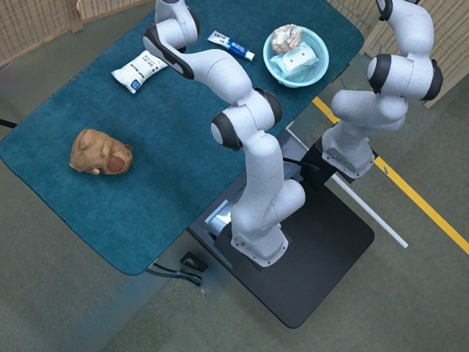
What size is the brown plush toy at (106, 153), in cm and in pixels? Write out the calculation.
Real span ≈ 21.5 cm
Opposite edges: (71, 148), (132, 157)
Span in pixels = √((132 − 71)² + (157 − 148)²) = 62 px
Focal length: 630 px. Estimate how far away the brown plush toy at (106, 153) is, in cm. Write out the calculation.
Distance from the camera = focal length × real span ÷ span in pixels = 630 × 21.5 ÷ 62 = 218.5 cm
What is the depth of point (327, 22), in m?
2.620
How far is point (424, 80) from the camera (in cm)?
178.1
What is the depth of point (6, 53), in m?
3.027
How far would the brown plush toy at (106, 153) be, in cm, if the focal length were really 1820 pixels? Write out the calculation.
Distance from the camera = focal length × real span ÷ span in pixels = 1820 × 21.5 ÷ 62 = 631.1 cm
